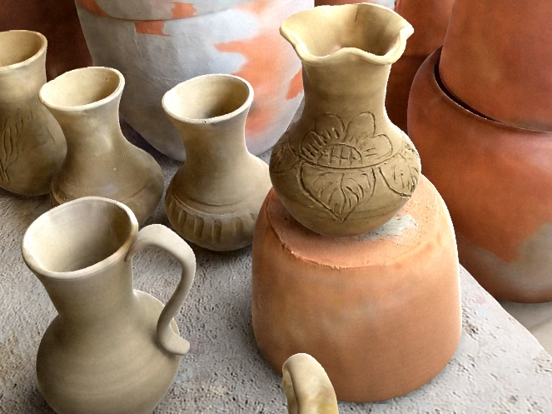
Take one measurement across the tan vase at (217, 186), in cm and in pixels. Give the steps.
Actual size ≈ 24.8 cm
Opposite edges: (214, 74), (220, 250)
Size in the image = √((220 - 214)² + (250 - 74)²) = 176 px
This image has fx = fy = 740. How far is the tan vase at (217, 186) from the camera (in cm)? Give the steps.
Distance = focal length × actual size / size in the image = 740 × 24.8 / 176 = 104.3 cm
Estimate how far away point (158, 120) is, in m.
1.157
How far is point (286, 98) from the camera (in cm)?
119.2
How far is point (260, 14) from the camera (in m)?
1.070
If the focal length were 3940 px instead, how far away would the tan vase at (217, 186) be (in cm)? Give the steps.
Distance = focal length × actual size / size in the image = 3940 × 24.8 / 176 = 555.2 cm
